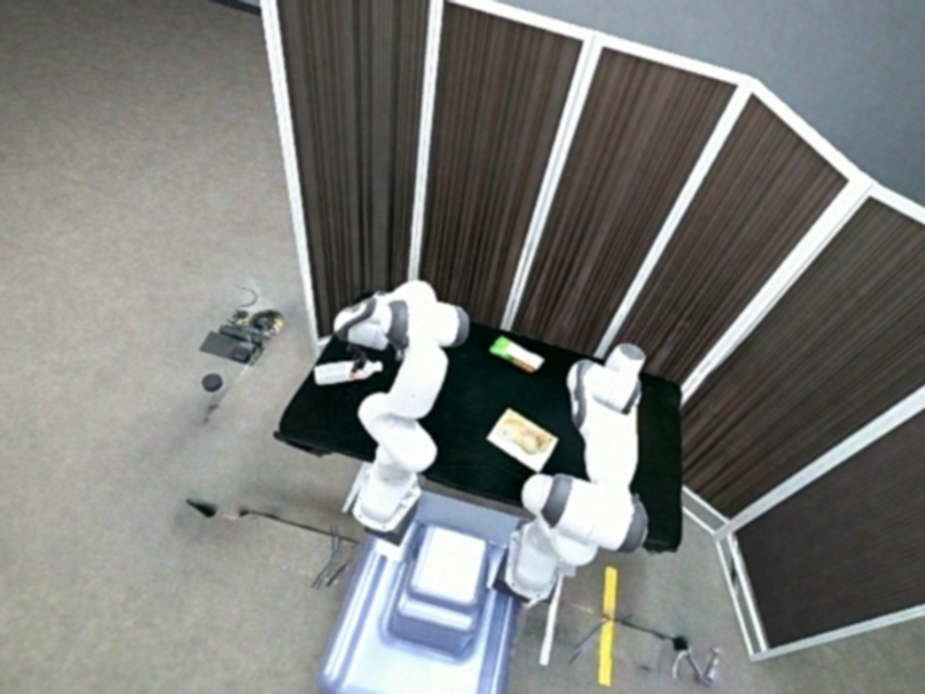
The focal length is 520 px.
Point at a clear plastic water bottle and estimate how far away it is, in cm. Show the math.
Pixel: (336, 371)
Endpoints: (315, 375), (377, 366)
Apparent size = √((377 - 315)² + (375 - 366)²) = 63 px
Actual size ≈ 21.4 cm
Depth = focal length × actual size / apparent size = 520 × 21.4 / 63 = 176.6 cm
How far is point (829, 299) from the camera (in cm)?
162.3
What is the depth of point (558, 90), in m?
1.825
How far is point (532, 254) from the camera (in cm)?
238.2
